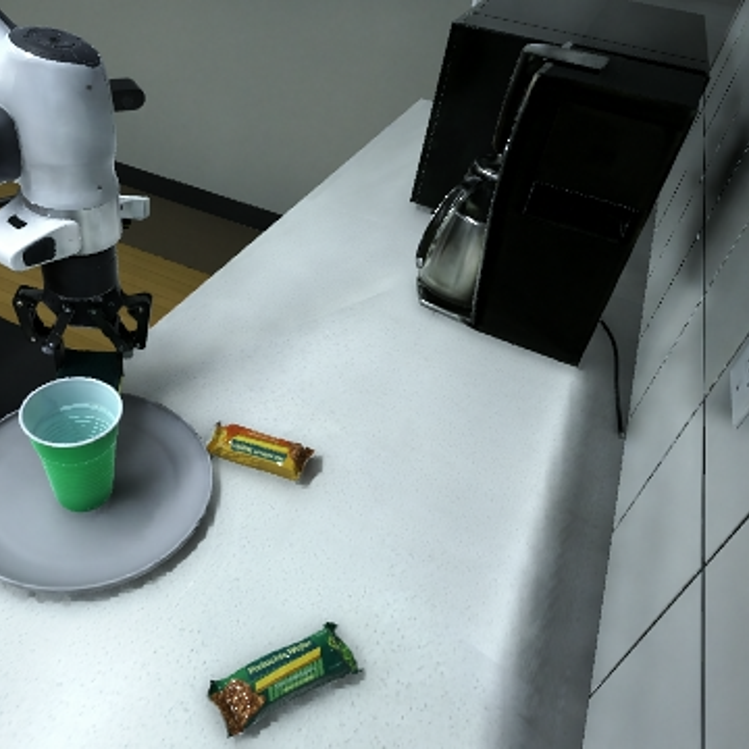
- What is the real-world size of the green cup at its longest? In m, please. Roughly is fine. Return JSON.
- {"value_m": 0.13}
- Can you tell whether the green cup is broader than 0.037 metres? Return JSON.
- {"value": true}
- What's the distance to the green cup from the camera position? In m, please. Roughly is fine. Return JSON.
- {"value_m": 0.68}
